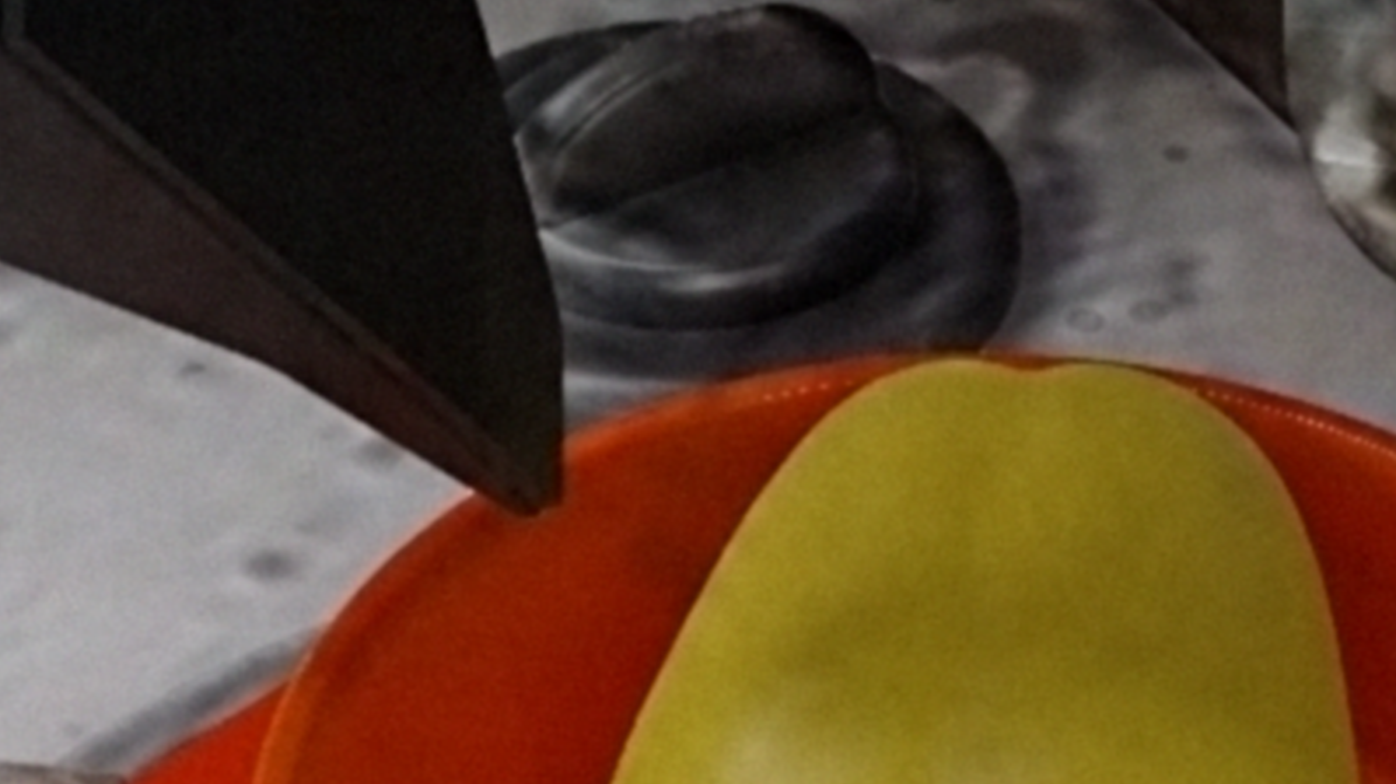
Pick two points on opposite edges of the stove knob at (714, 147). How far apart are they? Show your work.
Real span ~ 2.4 cm
Edge pixels: (681, 21), (760, 321)
Span in pixels = sqrt((760 - 681)**2 + (321 - 21)**2) = 310 px
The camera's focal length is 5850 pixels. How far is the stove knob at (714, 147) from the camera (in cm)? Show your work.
Depth = focal length * real span / span in pixels = 5850 * 2.4 / 310 = 45.3 cm
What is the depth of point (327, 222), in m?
0.291
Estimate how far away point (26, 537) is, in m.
0.440
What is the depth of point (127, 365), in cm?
45.6
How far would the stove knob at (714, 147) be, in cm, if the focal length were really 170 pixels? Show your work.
Depth = focal length * real span / span in pixels = 170 * 2.4 / 310 = 1.3 cm
